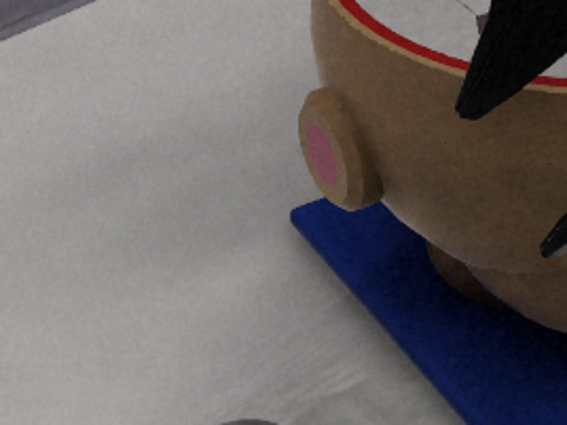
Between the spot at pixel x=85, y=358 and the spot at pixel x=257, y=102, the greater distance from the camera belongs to the spot at pixel x=257, y=102.
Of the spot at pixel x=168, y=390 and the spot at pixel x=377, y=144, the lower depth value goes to the spot at pixel x=377, y=144.
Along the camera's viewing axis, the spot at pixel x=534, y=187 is 413 mm out.
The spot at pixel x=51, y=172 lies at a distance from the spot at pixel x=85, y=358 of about 131 mm.
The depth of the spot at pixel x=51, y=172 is 641 mm.
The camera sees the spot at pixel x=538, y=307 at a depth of 467 mm.
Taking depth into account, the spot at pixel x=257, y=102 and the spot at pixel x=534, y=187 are 282 mm apart.
